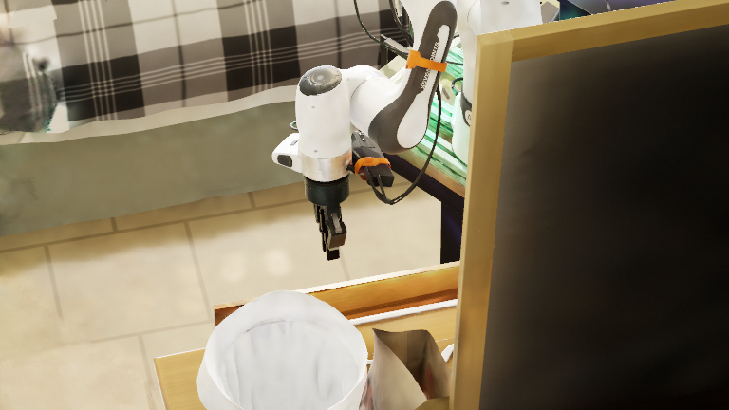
From the spot at (570, 37), how far is the white coat hanger located at (352, 322) in meters? Round it. Use a full sentence.
=> The 3D distance between the spot at (570, 37) and the white coat hanger located at (352, 322) comes to 1.2 m.
From the camera's point of view, is the white coat hanger located at (352, 322) more than 3 m away? True or false?
=> True.
Estimate the distance from the camera to the spot at (663, 61). Measure in meters. Round it. Use a full sentence.
=> Judging by eye, the spot at (663, 61) is 3.4 m from the camera.
From this vantage point, how far off is the spot at (173, 117) in meters? Round it. Use a full sentence.
=> Judging by eye, the spot at (173, 117) is 5.5 m from the camera.
what is distance of the spot at (570, 37) to the camera
Measure in meters. Round it. Use a full sentence.
=> The distance between the lens and the spot at (570, 37) is 3.3 m.
please estimate depth for the spot at (178, 11)
Measure in meters. Round it. Tell me briefly.
=> The depth at the spot at (178, 11) is 5.3 m.
Judge whether the spot at (636, 344) lies more than 1.7 m away from the camera. True or false?
=> True.
Of the spot at (524, 73) and the spot at (56, 175), is the latter farther from the camera? True or false?
=> True.
